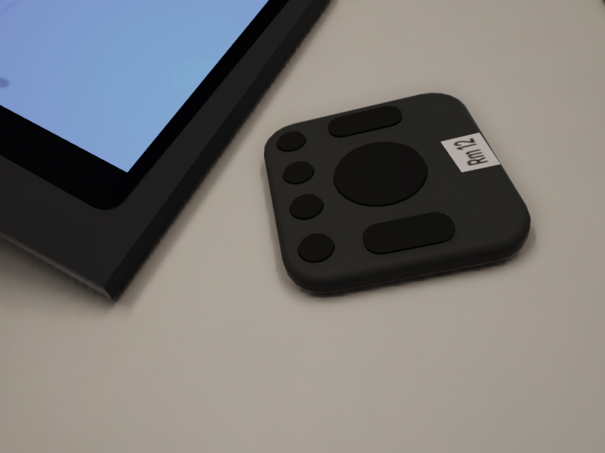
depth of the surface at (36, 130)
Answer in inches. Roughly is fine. 8 in
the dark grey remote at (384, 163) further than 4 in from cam yep
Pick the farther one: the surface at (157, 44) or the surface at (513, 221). the surface at (157, 44)
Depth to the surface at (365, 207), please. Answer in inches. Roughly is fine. 7 in
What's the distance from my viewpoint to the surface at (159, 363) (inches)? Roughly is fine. 7 in
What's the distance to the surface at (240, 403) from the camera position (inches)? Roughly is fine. 6 in
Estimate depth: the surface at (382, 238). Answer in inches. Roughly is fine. 7 in
